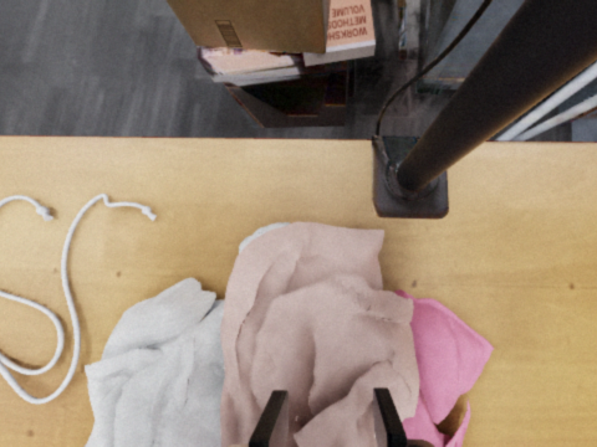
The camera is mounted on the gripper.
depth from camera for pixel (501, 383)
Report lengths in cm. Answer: 21.4 cm.
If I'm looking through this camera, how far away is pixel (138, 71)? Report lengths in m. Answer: 1.376 m.
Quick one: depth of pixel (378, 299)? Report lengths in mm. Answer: 181 mm.
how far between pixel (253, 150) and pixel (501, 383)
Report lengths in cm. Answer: 33.6 cm.
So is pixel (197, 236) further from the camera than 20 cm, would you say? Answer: Yes.
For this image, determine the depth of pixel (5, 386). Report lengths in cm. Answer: 28.7 cm.
